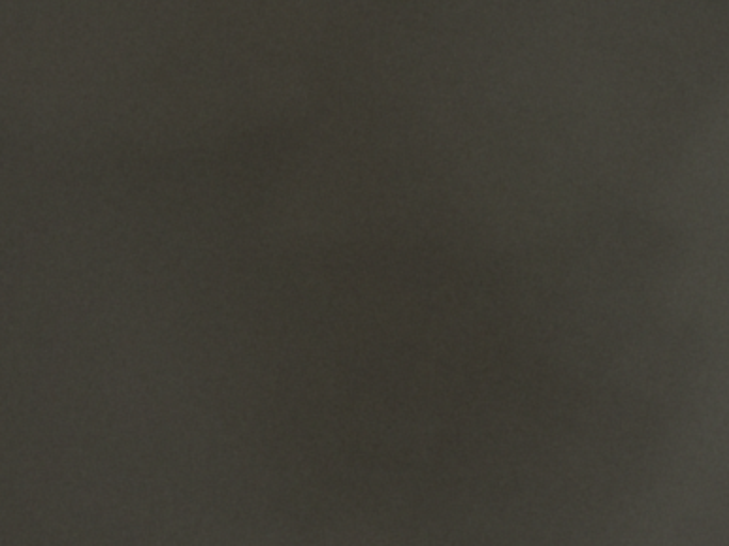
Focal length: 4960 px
I'm checking: the spot at (515, 21) further than 120 centimeters from the camera? -> no
How far is the spot at (684, 415) to the spot at (157, 526)? -> It's about 8.9 centimeters.
Find the distance between the spot at (80, 192) and the spot at (460, 40). -> My estimate is 7.3 centimeters.
